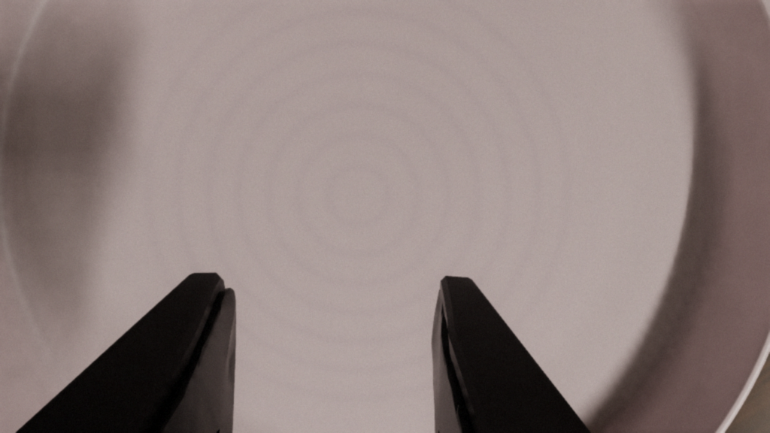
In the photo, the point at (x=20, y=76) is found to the left of the gripper.
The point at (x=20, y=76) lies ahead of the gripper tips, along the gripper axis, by 9 cm.
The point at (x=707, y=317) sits 17 cm from the camera.
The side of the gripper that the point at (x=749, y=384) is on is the right.
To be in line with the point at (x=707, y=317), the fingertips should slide 8 cm right.
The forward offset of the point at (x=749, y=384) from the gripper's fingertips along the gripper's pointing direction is 4 cm.
